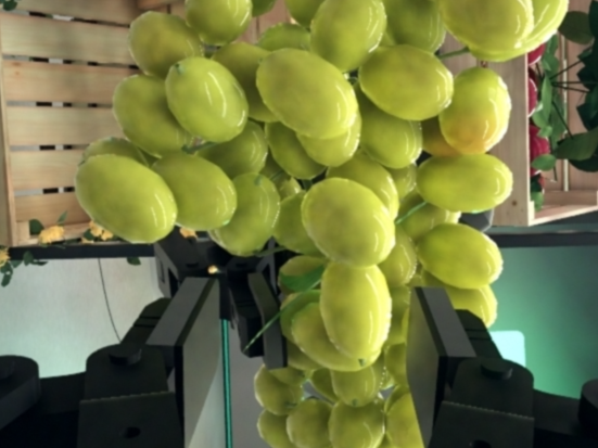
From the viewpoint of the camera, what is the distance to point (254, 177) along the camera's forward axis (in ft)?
0.64

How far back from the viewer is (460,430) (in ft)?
0.29

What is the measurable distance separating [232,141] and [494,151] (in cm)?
88.9

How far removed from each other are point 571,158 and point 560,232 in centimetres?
13.8

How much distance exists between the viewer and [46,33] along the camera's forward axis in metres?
1.21

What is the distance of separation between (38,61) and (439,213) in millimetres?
1138

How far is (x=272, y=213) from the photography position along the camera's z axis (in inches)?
7.79

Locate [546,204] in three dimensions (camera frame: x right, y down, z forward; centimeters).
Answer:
(47.6, -3.7, 134.5)

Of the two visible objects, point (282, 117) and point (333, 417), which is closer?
point (282, 117)

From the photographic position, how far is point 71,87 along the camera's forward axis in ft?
4.10

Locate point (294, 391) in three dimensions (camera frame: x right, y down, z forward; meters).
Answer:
(-0.002, 0.062, 0.265)

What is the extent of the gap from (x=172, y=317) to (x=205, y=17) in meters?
0.10

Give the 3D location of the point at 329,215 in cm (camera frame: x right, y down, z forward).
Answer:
(0.7, -0.2, 16.2)

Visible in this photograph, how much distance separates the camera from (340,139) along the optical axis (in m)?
0.19

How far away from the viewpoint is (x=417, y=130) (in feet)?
0.65

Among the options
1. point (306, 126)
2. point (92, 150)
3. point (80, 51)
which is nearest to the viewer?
point (306, 126)

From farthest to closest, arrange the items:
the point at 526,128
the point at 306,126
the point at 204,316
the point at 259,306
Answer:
1. the point at 526,128
2. the point at 259,306
3. the point at 306,126
4. the point at 204,316

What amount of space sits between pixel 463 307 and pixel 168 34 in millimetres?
117

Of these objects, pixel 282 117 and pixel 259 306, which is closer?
pixel 282 117

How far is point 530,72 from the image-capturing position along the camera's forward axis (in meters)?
1.17

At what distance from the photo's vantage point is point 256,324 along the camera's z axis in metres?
0.23

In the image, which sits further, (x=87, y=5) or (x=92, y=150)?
(x=87, y=5)

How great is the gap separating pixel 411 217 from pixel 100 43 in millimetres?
1187
